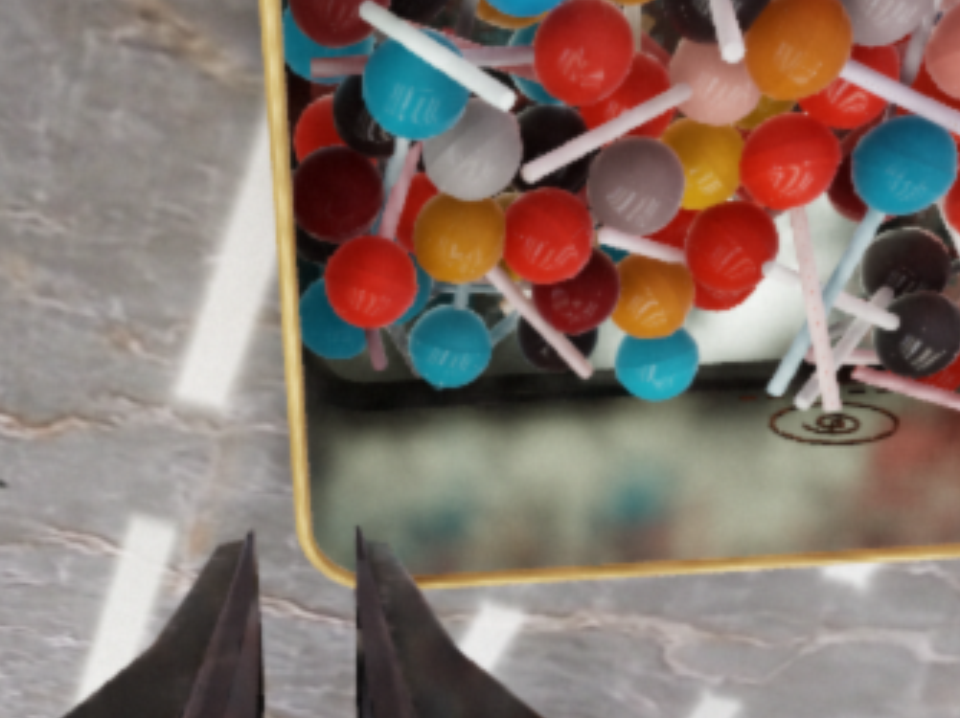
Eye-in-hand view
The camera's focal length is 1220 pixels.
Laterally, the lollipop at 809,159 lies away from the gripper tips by seven centimetres right.
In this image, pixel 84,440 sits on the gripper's left.
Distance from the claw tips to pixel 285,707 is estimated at fourteen centimetres.
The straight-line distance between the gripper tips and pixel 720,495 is nine centimetres.
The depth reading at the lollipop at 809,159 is seventeen centimetres.
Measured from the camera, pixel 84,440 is twenty-three centimetres away.
